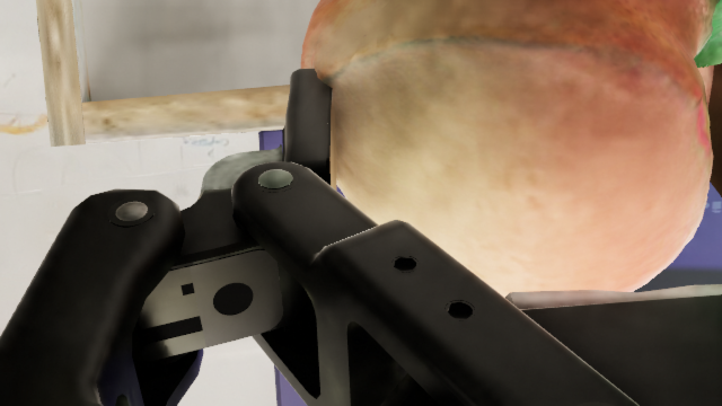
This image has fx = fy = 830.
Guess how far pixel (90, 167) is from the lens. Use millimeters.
1480
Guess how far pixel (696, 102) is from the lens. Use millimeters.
120
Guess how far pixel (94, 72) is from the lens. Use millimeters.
256
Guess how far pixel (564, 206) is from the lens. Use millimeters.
122
